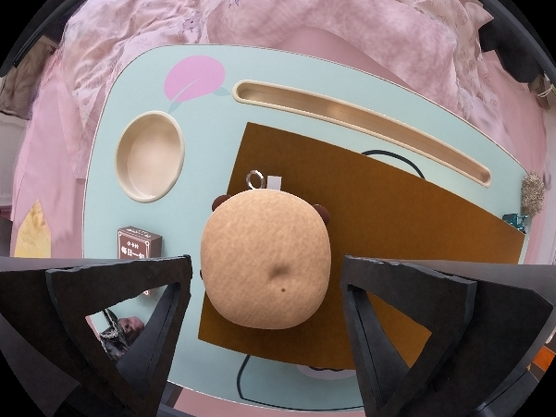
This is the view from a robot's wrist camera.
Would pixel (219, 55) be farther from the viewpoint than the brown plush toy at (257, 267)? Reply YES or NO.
YES
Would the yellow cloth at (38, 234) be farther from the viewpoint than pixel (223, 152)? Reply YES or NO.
YES
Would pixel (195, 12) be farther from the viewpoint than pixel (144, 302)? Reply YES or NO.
YES
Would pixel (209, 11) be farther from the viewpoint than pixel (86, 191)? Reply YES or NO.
YES
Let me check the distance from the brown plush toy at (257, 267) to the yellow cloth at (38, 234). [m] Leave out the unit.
0.803
